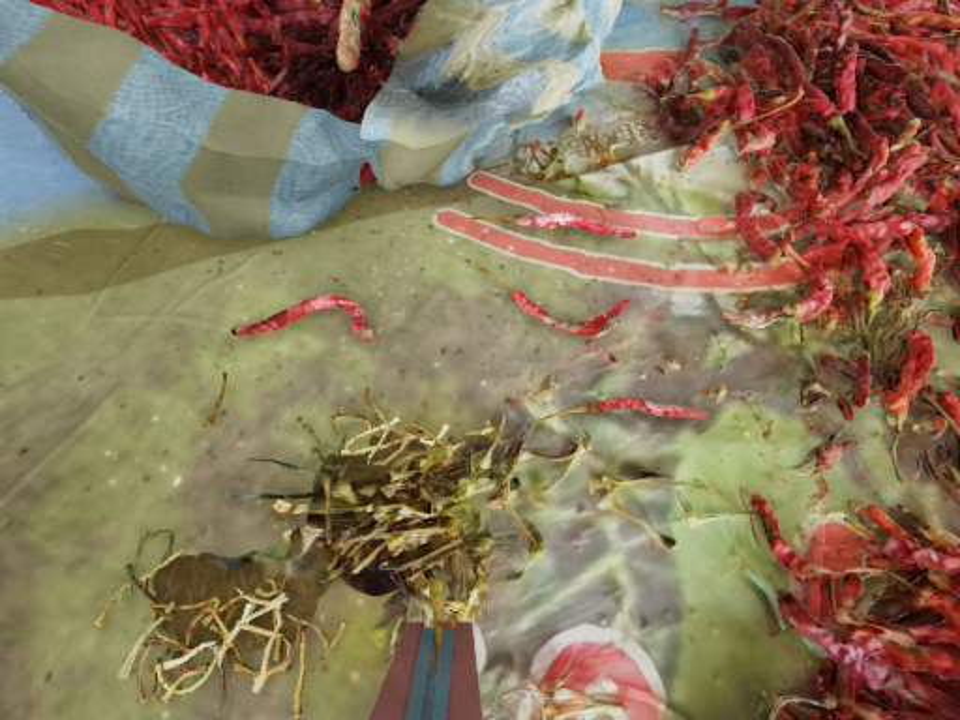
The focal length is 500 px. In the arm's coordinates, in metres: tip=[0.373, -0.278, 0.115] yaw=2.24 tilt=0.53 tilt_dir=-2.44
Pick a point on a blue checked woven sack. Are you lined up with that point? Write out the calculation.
Blue checked woven sack: at (495, 59)
Going straight down, the gripper lands at: (465, 644)
Gap right in the picture ≈ 0.020 m
Gap up in the picture ≈ 0.373 m
Picture right, in the arm's axes = (cos(yaw), sin(yaw)) = (cos(2.24), sin(2.24)) = (-0.620, 0.784)
Picture up, in the arm's axes = (-sin(yaw), cos(yaw)) = (-0.784, -0.620)
Move = gap right × picture right + gap up × picture up = 0.020 × (-0.620, 0.784) + 0.373 × (-0.784, -0.620) = (-0.305, -0.216) m
Target = tip + move = (0.373, -0.278) + (-0.305, -0.216) = (0.068, -0.494) m
Distance to move = √((-0.305)² + (-0.216)²) = 0.374 m
Lined up (within 0.02 m)? 0.374 ≥ 0.02, so no
